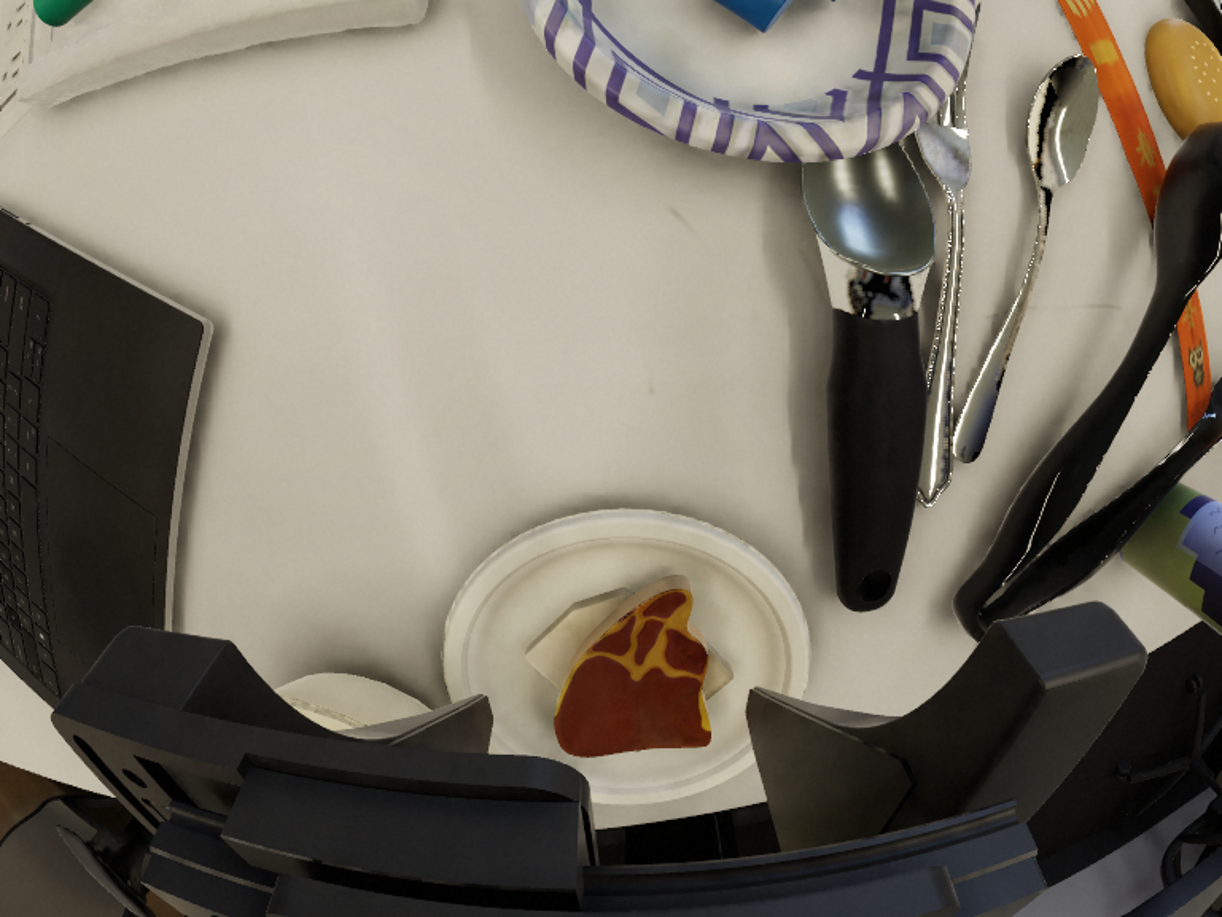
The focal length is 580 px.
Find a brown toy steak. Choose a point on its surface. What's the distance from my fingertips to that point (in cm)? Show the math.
Where the fingertips would meet: pixel (618, 705), depth ≈ 15.5 cm
Brown toy steak: pixel (613, 701), depth ≈ 21.5 cm
Ahead = object depth - fingertip depth = 21.5 - 15.5 = 6.0 cm
Right of the fingertips ≈ -0.1 cm
Down from the fingertips ≈ 2.5 cm
Total distance = √(ahead² + right² + down²) = √(6.0² + (-0.1)² + 2.5²) = 6.5 cm
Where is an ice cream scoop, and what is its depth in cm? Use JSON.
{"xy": [887, 403], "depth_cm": 17.0}
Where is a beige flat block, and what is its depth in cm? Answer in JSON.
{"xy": [548, 655], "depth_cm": 22.1}
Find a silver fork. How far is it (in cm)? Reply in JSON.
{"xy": [937, 472], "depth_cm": 20.1}
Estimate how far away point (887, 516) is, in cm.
18.7
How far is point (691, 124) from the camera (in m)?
0.14
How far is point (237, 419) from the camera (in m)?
0.21
